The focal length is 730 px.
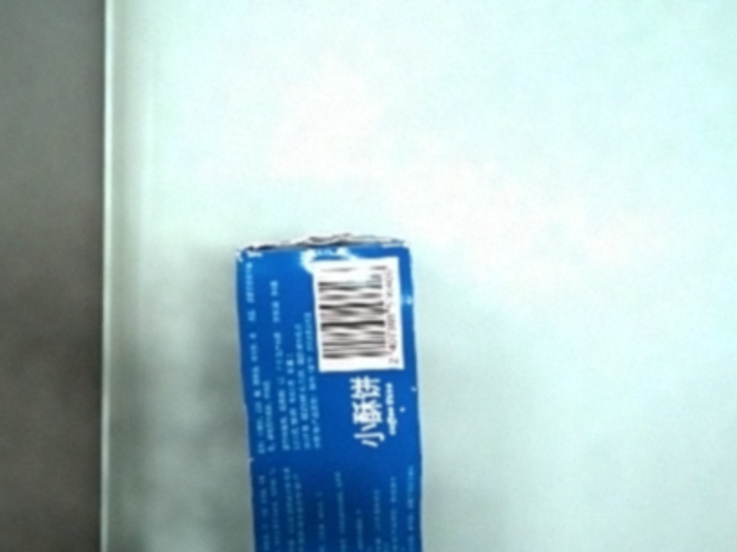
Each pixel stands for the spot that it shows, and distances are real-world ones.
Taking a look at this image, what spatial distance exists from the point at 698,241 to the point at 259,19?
18.6 cm

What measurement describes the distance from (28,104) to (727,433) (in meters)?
0.30

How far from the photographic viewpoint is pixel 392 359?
0.23 m

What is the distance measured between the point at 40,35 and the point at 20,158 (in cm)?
5.0

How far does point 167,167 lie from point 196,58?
44 mm

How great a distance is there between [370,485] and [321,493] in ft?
0.05

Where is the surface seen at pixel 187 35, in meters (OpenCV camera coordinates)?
(-0.070, -0.093, 0.276)

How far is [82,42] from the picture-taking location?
279 mm

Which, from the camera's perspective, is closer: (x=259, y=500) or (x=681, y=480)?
(x=259, y=500)

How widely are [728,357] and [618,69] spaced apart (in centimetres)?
11.5

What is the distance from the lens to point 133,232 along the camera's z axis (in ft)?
0.91

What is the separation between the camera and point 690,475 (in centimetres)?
28.7

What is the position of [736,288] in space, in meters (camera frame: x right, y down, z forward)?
(0.136, 0.004, 0.285)

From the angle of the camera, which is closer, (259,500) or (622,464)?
(259,500)

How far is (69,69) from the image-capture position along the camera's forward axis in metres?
0.28

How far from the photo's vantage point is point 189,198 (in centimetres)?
27.9

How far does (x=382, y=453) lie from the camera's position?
22.6cm

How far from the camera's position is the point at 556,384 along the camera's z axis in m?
0.28

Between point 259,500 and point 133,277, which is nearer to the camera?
point 259,500

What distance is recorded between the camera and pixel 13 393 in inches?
11.13

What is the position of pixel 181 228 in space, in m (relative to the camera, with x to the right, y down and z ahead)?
(-0.073, -0.018, 0.279)
